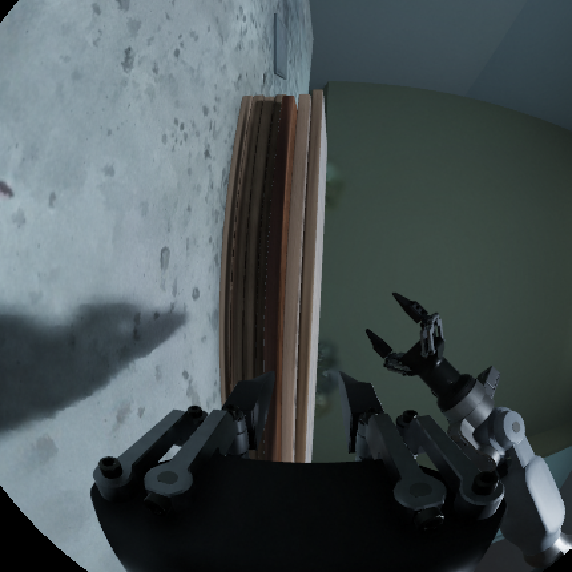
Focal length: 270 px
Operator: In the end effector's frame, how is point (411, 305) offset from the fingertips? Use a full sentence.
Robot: The fingertips will meet point (411, 305) after a gripper-frame move of 14.5 cm to the right, 1.3 cm up and 22.3 cm forward.
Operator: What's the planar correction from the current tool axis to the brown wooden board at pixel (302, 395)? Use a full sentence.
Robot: In the plane at right angles to the fingers, the tool must move to align with the brown wooden board at pixel (302, 395) by 1.0 cm to the left and 8.5 cm down.
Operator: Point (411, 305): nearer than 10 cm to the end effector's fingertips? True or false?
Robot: false
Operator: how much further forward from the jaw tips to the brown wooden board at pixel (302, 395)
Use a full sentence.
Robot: In the pointing direction, the distance still to close between the jaws and the brown wooden board at pixel (302, 395) is 14.8 cm.
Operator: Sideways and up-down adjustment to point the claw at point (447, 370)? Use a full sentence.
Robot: Lining up the fingers on point (447, 370) means moving them 19.8 cm to the right and 8.5 cm down.
